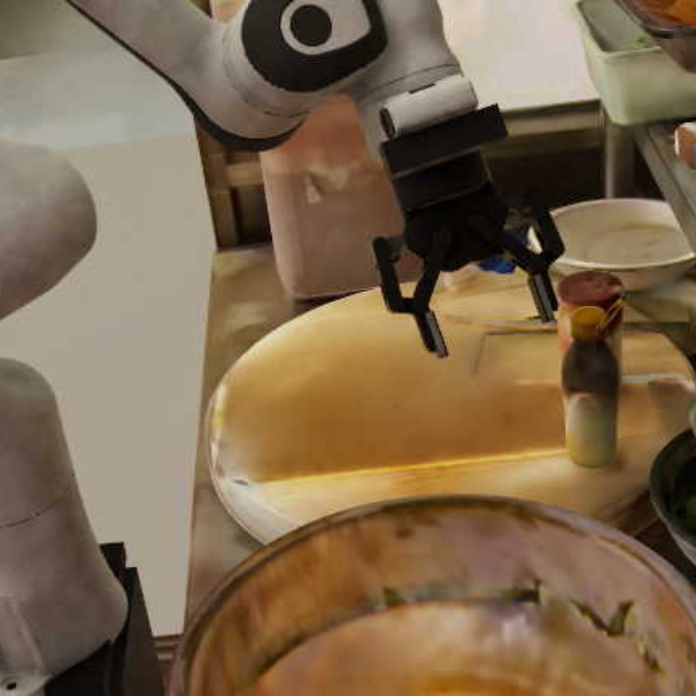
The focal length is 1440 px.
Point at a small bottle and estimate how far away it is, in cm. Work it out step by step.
Location: (588, 439)
Opposite edges: (561, 379), (620, 383)
Size in the image = sqrt((620 - 561)^2 + (383 - 379)^2) = 59 px
Real size: about 5.2 cm
Distance = focal length * real size / size in the image = 1440 * 5.2 / 59 = 126.9 cm
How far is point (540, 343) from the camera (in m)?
1.530
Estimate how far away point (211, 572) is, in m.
1.365
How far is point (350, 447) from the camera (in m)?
1.423
